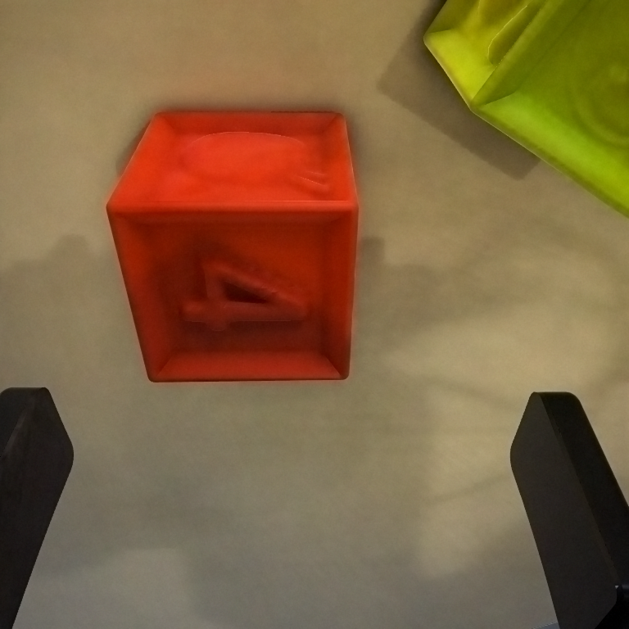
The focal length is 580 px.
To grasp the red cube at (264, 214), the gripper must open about 0.054 metres.
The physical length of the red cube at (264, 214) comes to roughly 0.076 metres.
